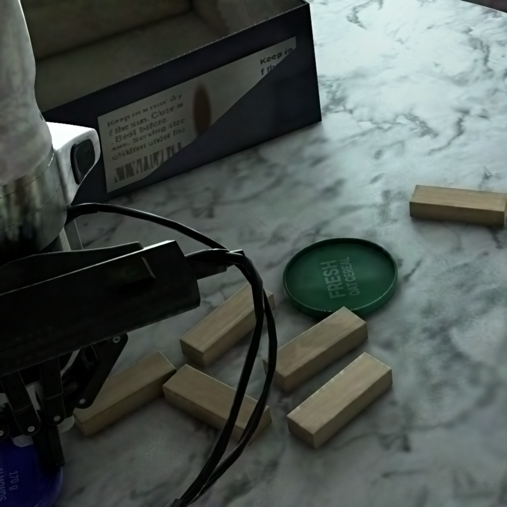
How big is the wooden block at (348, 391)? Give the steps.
Real size ≈ 7.8 cm
Edge pixels: (296, 436), (382, 363)
Size in the image = sqrt((382 - 296)^2 + (436 - 363)^2) = 113 px
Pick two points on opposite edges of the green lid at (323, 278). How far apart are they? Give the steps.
Real size ≈ 8.8 cm
Edge pixels: (282, 281), (397, 274)
Size in the image = sqrt((397 - 282)^2 + (281 - 274)^2) = 115 px
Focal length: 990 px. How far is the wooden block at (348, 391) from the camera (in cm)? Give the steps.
Distance from the camera = focal length * real size / size in the image = 990 * 7.8 / 113 = 68.3 cm
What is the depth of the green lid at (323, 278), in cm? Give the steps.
Distance from the camera = focal length * real size / size in the image = 990 * 8.8 / 115 = 75.8 cm
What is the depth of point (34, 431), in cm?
61.1
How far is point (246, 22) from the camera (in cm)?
102.0
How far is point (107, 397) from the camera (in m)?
0.677
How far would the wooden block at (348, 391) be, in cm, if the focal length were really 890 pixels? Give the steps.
Distance from the camera = focal length * real size / size in the image = 890 * 7.8 / 113 = 61.4 cm
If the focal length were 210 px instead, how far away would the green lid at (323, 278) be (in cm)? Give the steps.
Distance from the camera = focal length * real size / size in the image = 210 * 8.8 / 115 = 16.1 cm
